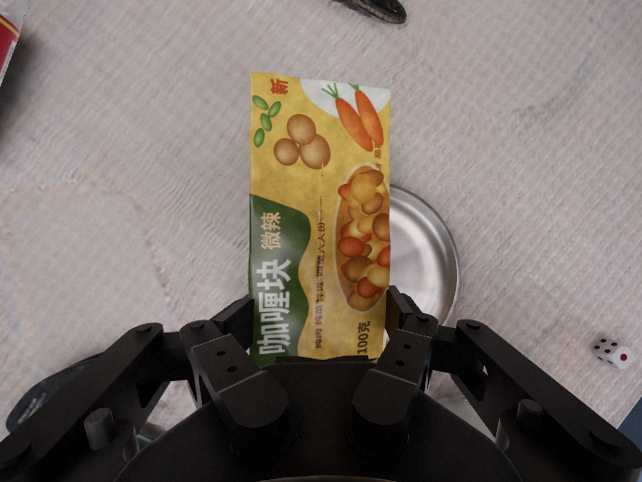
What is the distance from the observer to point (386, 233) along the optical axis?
5.44 inches

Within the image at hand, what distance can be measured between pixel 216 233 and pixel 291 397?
0.507 ft

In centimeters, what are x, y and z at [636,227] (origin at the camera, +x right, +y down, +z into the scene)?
(25.9, -1.1, 19.7)

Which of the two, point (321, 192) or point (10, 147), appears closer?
point (321, 192)

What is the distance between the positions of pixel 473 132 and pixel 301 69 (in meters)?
0.141

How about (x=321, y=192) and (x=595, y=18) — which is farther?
(x=595, y=18)

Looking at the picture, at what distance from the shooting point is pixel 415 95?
20.0 cm

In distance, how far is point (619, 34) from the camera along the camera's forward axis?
0.201 m

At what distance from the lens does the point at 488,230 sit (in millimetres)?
198

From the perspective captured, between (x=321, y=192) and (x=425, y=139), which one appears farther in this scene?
(x=425, y=139)

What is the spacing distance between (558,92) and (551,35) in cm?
4.4

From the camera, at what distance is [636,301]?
0.196m

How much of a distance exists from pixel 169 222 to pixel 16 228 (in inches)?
4.19

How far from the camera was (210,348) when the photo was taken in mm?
81

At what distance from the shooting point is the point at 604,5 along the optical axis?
0.201 metres

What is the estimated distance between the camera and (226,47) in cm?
20.1

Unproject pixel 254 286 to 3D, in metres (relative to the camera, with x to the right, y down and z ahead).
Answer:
(-0.032, 0.023, 0.130)

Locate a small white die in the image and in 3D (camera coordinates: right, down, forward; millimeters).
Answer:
[620, 353], at (229, 86, 182)
